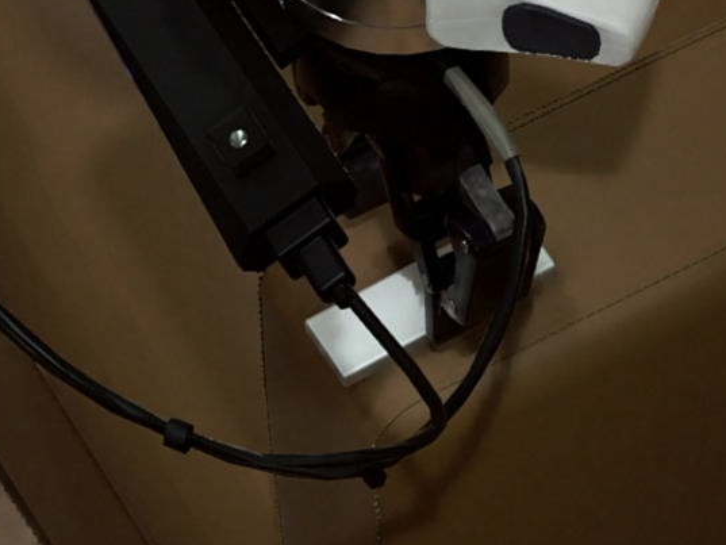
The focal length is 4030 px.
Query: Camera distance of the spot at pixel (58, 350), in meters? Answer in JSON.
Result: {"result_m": 1.82}
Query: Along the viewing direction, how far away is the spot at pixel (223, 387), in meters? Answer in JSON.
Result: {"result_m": 1.73}
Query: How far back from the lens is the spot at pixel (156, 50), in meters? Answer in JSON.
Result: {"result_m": 1.28}
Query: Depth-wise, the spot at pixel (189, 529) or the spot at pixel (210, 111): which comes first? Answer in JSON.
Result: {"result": "spot at pixel (210, 111)"}
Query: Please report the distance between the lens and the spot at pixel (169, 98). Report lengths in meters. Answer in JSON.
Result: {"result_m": 1.27}
